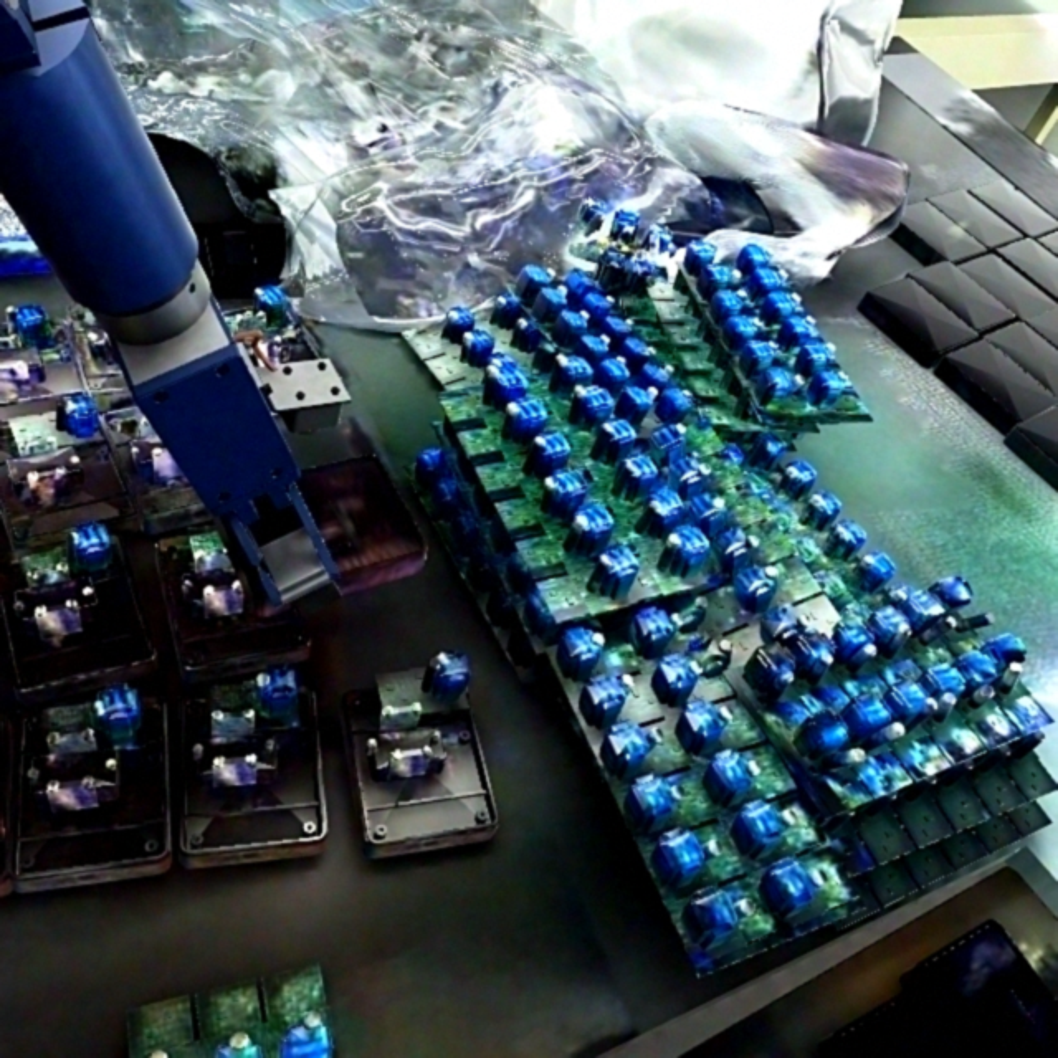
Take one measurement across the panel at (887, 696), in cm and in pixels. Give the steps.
Actual span ≈ 9.4 cm
Opposite edges: (854, 616), (922, 778)
Apparent span = √((922 - 854)² + (778 - 616)²) = 176 px
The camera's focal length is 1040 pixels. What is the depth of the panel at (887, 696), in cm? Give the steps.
Depth = focal length × actual span / apparent span = 1040 × 9.4 / 176 = 55.5 cm
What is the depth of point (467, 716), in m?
0.61
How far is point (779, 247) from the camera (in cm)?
88.6
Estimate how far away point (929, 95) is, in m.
1.36
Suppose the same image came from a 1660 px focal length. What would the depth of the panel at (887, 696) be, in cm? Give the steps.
Depth = focal length × actual span / apparent span = 1660 × 9.4 / 176 = 88.7 cm
